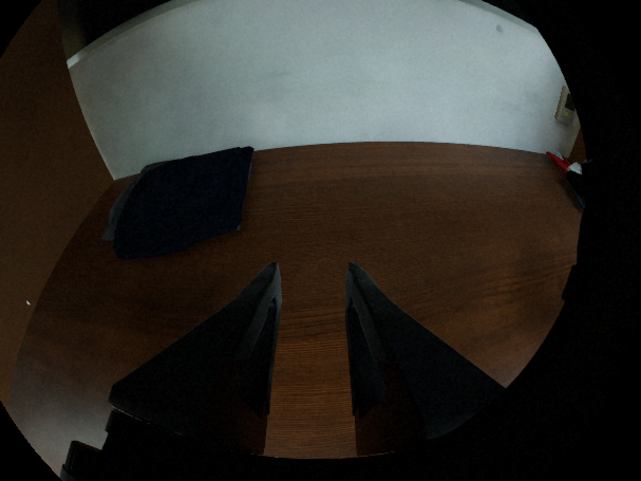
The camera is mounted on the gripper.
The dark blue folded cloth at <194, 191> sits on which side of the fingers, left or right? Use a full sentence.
With the gripper as reference, the dark blue folded cloth at <194, 191> sits to the left.
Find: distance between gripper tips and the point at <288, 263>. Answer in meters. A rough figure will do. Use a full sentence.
The separation between the fingertips and the point at <288, 263> measures 0.19 m.
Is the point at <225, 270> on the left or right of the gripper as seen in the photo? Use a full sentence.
To line up with the point at <225, 270>, the gripper must shift left.
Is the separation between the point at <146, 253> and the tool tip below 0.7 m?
Yes.
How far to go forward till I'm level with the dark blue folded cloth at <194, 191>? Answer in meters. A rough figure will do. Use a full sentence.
Looking down the gripper's axis, the fingertips are behind the dark blue folded cloth at <194, 191> by 0.28 m.
